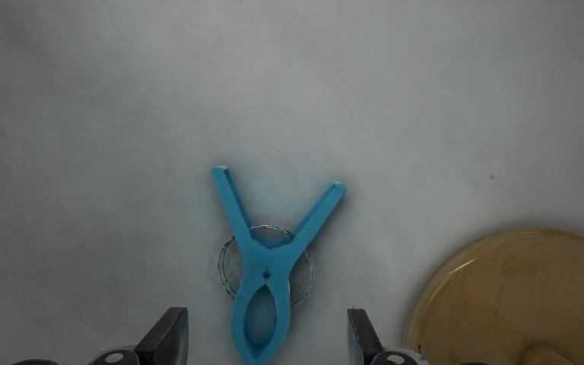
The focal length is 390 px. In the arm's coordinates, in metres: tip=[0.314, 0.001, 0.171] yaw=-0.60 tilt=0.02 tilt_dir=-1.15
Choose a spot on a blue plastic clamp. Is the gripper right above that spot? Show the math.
Blue plastic clamp: at (258, 248)
Where the gripper would land: (271, 270)
Error right in the picture ≈ -0.008 m
Error up in the picture ≈ 0.014 m
Picture right, in the arm's axes = (cos(yaw), sin(yaw)) = (cos(-0.60), sin(-0.60)) = (0.825, -0.565)
Picture up, in the arm's axes = (-sin(yaw), cos(yaw)) = (0.565, 0.825)
Move = error right · picture right + error up · picture up = -0.008 · (0.825, -0.565) + 0.014 · (0.565, 0.825) = (0.001, 0.016) m
Goal = tip + move = (0.314, 0.001) + (0.001, 0.016) = (0.315, 0.017) m
Distance to move = √(0.001² + 0.016²) = 0.016 m
Lined up (within 0.02 m)? 0.016 < 0.02, so yes
